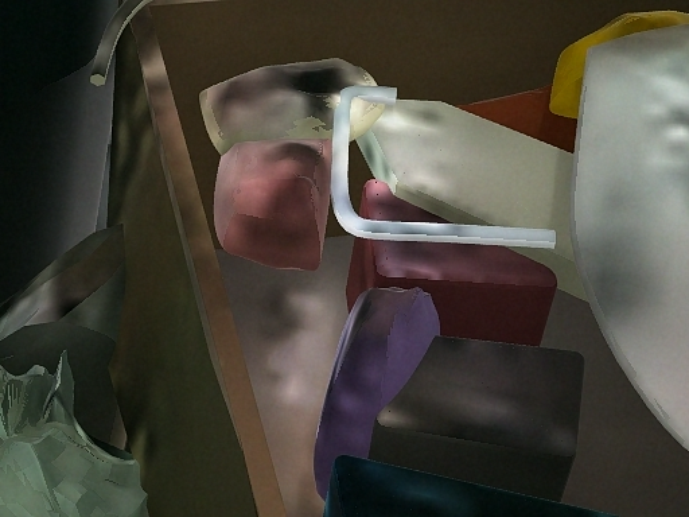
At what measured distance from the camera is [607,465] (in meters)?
0.58

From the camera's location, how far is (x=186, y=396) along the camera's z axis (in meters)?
0.48

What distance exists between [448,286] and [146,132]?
8.9 centimetres

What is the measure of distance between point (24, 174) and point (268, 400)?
10.5 centimetres

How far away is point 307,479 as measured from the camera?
56.5 centimetres

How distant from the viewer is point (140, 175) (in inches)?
20.53

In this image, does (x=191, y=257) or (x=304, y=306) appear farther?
(x=304, y=306)

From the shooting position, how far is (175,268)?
0.50 metres

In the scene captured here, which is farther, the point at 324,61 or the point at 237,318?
the point at 237,318

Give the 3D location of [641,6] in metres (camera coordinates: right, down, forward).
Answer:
(0.087, -0.074, 0.589)

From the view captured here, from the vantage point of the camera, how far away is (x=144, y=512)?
0.51m

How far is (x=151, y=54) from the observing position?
0.53m

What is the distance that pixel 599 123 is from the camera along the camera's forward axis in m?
0.52

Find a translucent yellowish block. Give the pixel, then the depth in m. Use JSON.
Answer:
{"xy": [308, 93], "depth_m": 0.548}

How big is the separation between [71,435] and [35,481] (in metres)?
0.02

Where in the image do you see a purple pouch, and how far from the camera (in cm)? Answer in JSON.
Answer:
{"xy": [384, 341], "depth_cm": 49.7}

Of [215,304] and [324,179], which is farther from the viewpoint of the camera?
[324,179]

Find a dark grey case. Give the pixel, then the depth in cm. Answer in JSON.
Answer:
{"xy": [467, 403], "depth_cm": 51.2}

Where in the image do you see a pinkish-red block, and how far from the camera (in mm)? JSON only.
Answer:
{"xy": [253, 221], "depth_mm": 521}

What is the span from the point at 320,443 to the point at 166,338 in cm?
5.1

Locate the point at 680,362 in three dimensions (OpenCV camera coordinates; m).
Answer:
(0.077, 0.024, 0.464)
